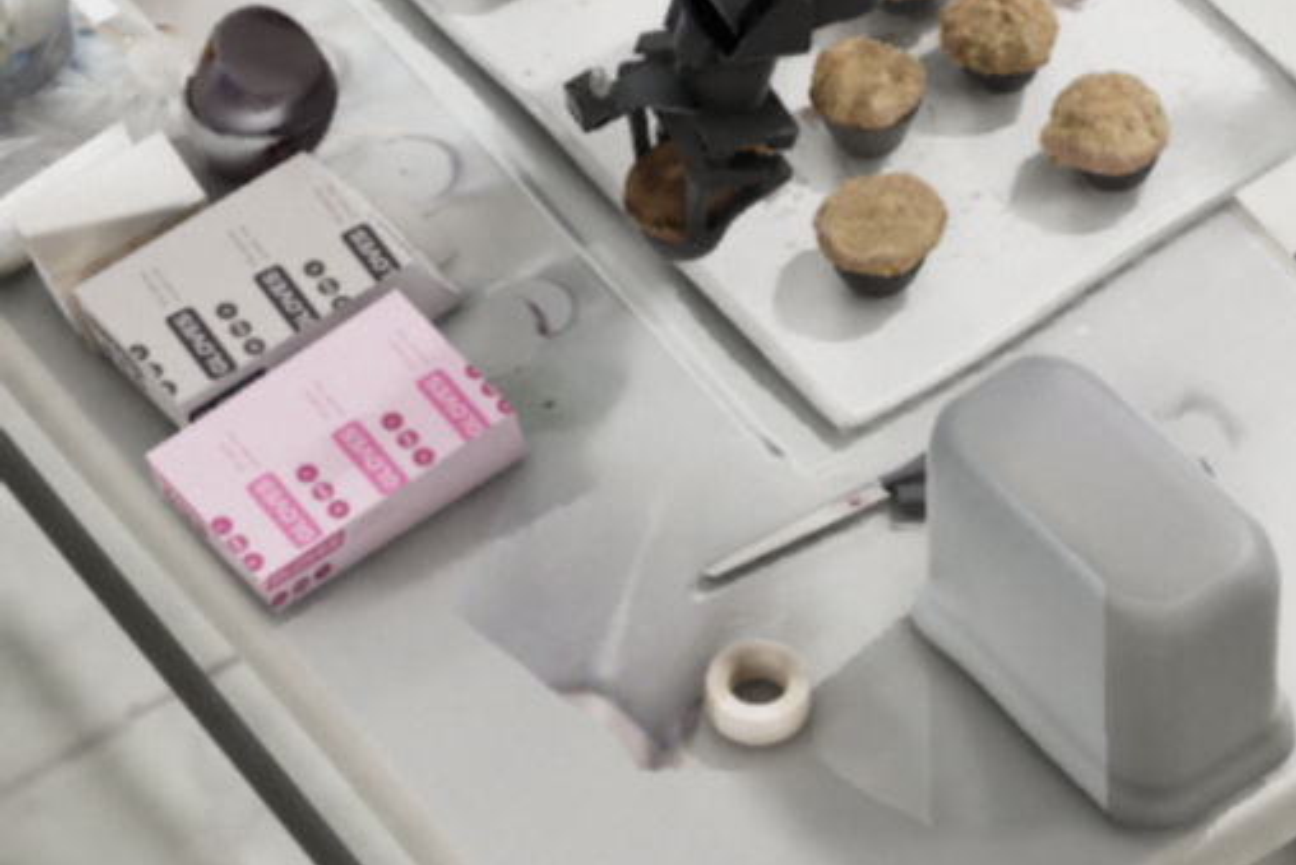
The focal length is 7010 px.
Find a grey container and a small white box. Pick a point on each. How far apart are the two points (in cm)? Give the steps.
Grey container: pixel (1141, 672), depth ≈ 404.6 cm
Small white box: pixel (95, 200), depth ≈ 434.4 cm
Gap in the image plane ≈ 70.1 cm
Depth gap = 434.4 − 404.6 = 29.8 cm
Total distance = √(gap in the image plane² + depth gap²) = √(70.1² + 29.8²) = 76.2 cm
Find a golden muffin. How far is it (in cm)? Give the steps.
Pixel: (889, 82)
Edge pixels: (844, 152), (880, 43)
Size in pixels = √((880 − 844)² + (152 − 43)²) = 115 px
Actual size ≈ 7.3 cm
Distance = focal length × actual size / size in pixels = 7010 × 7.3 / 115 = 445.0 cm
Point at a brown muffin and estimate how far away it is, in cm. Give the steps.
Pixel: (873, 215)
Edge pixels: (841, 278), (913, 175)
Size in pixels = √((913 − 841)² + (278 − 175)²) = 126 px
Actual size ≈ 7.9 cm
Distance = focal length × actual size / size in pixels = 7010 × 7.9 / 126 = 439.5 cm
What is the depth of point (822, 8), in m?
4.185
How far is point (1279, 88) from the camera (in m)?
4.501
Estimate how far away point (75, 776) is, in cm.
528.6
